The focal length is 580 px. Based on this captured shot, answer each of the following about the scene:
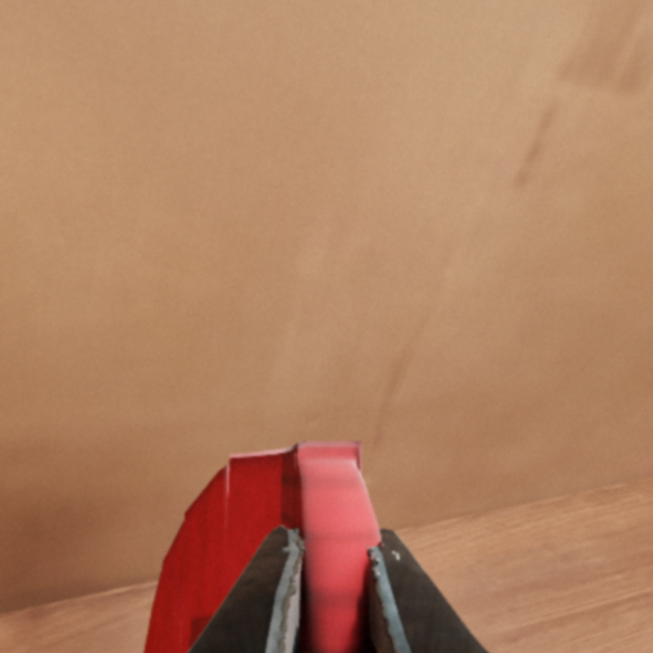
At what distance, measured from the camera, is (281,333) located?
1.869ft

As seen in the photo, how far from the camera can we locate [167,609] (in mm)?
284

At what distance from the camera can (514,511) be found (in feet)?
3.08

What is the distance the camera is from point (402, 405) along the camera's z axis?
70.1cm

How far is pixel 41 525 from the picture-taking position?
59.4 cm

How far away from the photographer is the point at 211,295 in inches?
20.25

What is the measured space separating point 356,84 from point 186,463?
0.41 m

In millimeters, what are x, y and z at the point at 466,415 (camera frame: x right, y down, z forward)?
(179, 106, 762)

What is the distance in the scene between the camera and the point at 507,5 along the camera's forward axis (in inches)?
18.06

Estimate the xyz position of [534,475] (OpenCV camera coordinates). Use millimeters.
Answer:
(319, 217, 917)

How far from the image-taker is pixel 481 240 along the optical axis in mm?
598

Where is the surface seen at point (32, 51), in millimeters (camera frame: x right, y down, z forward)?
(-188, -180, 357)

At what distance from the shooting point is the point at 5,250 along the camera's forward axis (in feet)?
1.39
